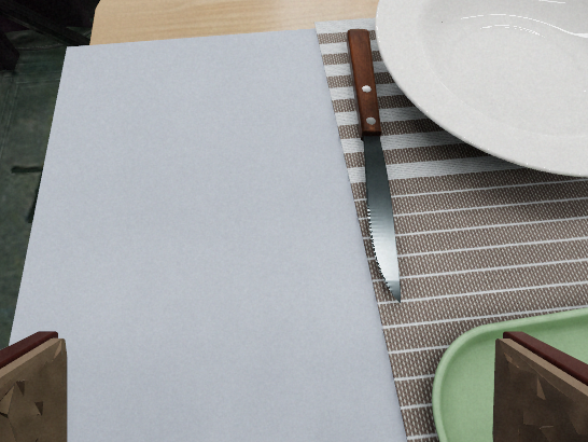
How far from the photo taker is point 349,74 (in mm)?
284

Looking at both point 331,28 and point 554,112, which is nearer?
point 554,112

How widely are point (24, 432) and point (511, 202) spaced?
258 mm

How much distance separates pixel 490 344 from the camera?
0.202 metres

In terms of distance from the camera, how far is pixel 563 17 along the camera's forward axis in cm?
29.3

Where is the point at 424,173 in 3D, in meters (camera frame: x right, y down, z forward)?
(0.084, -0.031, 0.249)

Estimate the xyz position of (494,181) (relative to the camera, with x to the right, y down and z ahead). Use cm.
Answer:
(12.8, -2.5, 24.8)

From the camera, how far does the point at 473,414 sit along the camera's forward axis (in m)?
0.189

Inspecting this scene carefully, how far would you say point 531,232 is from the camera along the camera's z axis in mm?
234

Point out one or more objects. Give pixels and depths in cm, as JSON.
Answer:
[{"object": "knife", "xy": [379, 196], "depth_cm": 23.3}]

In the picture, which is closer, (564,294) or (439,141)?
(564,294)

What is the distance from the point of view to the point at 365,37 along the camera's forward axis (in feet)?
0.932

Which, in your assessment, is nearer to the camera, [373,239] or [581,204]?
[373,239]

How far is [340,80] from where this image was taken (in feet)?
0.923

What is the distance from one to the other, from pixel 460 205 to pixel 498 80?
10.6 cm

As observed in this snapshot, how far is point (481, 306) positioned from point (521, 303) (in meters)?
0.022

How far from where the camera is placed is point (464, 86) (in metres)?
0.272

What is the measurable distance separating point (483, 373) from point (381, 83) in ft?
0.651
